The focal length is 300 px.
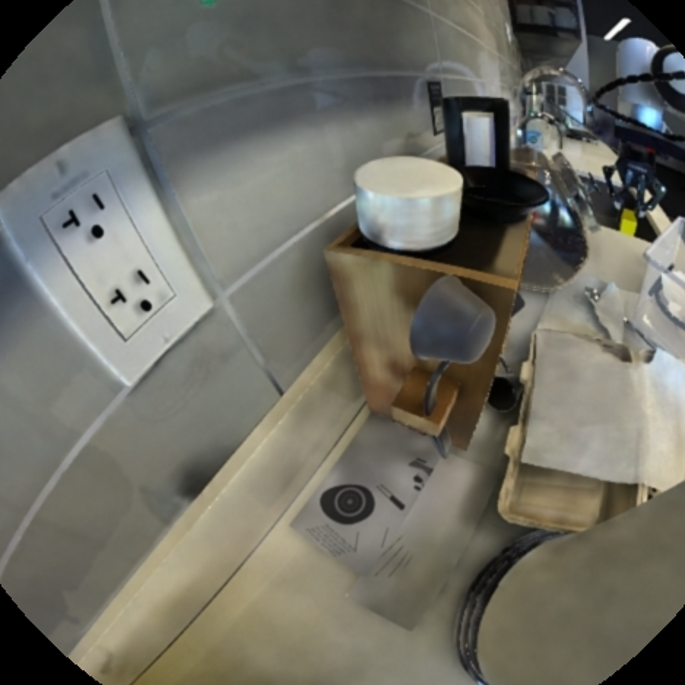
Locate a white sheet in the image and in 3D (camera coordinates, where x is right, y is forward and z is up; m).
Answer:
(582, 393), at (0.231, 0.220, -0.052)

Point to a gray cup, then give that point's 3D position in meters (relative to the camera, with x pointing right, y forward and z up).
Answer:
(443,332), at (0.040, 0.115, 0.004)

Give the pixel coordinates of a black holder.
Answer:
(471,104)

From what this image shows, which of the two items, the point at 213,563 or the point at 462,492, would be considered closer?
the point at 213,563

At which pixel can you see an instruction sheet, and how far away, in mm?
[371, 487], 262 mm

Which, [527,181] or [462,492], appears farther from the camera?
[462,492]

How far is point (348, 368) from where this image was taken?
27.4 cm

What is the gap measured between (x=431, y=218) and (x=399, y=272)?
0.035 meters

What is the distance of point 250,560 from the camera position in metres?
0.229

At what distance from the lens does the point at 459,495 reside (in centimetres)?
23.5

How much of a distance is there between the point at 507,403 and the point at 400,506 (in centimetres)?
14.6

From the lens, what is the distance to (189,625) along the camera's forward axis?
0.176 metres

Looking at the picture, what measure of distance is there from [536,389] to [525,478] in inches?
3.46

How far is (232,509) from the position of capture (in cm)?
19.6

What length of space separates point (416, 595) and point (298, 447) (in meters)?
0.170

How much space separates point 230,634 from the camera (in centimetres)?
17.2

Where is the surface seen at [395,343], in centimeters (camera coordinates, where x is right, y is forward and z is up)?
(3.7, 20.7, -0.1)

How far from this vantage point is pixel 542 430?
21.7cm

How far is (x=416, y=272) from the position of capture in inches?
5.91

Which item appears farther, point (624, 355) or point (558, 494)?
point (624, 355)

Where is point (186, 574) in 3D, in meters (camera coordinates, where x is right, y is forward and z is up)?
(-0.127, 0.166, -0.189)
